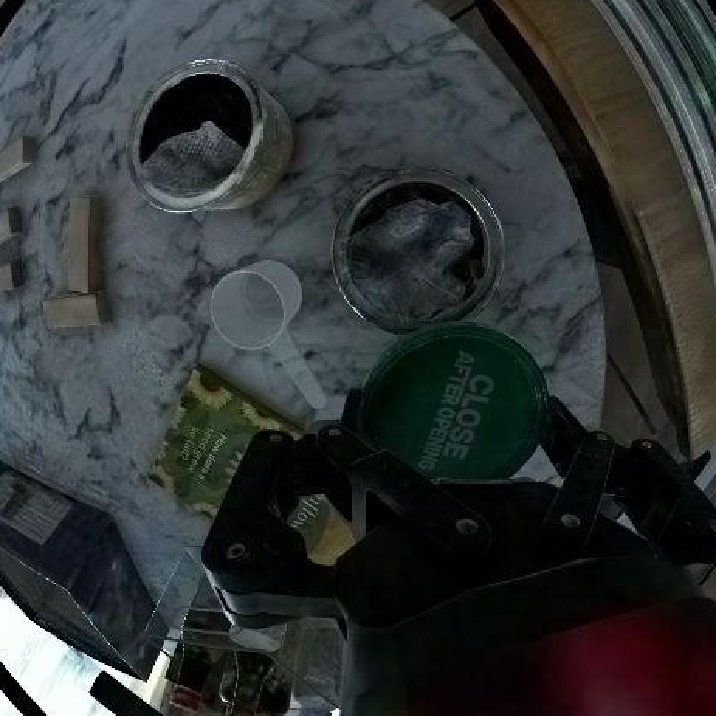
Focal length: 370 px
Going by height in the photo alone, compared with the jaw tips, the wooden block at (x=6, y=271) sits higher.
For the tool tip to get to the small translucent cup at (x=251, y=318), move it 4.9 inches left, 0.8 inches up and 3.2 inches forward.
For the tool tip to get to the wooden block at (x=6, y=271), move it 15.1 inches left, 3.3 inches up and 2.5 inches forward.
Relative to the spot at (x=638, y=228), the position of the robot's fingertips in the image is lower.
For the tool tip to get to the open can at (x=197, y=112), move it 5.7 inches left, 6.3 inches up and 2.0 inches forward.
